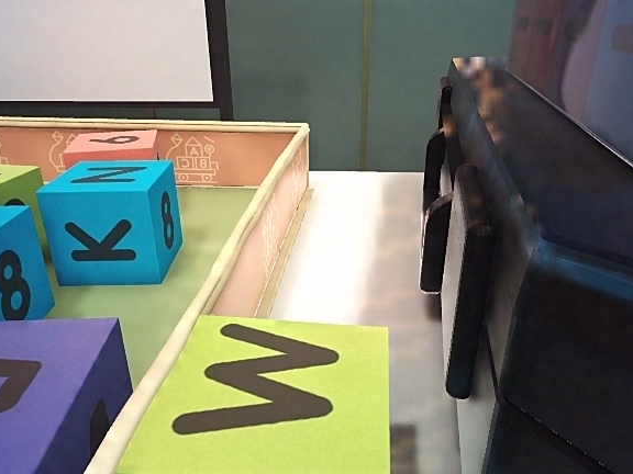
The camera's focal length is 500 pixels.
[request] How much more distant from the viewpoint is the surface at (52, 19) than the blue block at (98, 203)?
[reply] 37.1 inches.
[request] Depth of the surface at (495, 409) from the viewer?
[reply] Close to 3.6 inches.
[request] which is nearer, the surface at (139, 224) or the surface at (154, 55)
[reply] Pretty sure it's the surface at (139, 224).
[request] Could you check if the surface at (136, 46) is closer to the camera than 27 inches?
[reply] No
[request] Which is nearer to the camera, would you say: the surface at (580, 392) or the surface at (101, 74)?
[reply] Looks like the surface at (580, 392).
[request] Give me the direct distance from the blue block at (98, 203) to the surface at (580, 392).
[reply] roughly 8.0 inches
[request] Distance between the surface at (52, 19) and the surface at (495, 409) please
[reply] About 53.8 inches, straight-line.
